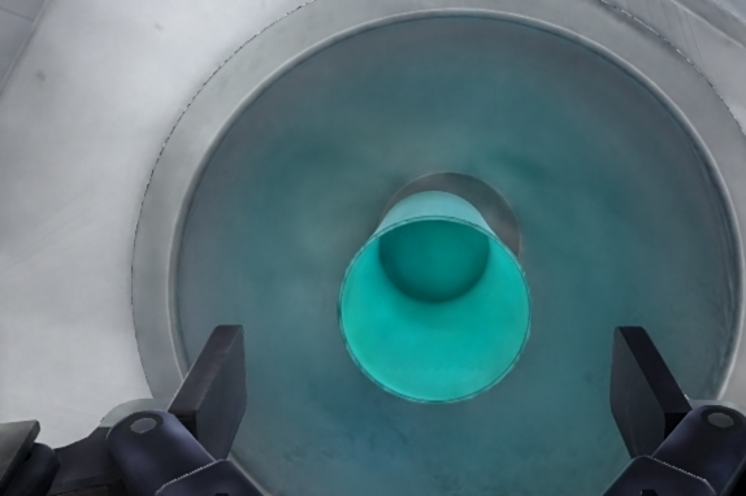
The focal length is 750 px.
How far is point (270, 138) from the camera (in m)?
0.212
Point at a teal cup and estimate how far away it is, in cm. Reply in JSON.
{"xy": [442, 340], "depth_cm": 22.2}
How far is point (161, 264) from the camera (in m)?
0.190
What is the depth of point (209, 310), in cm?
21.0
